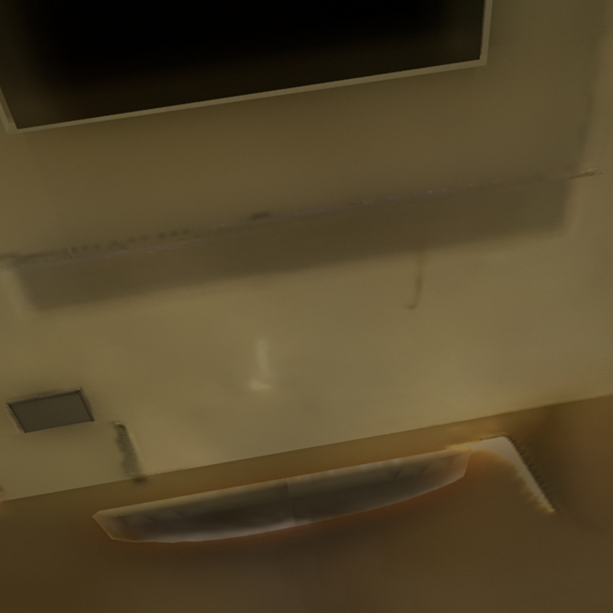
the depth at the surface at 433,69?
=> 59.0 centimeters.
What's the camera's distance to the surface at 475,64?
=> 59.1 centimeters.
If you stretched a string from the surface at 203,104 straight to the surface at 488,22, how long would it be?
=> 18.8 centimeters.
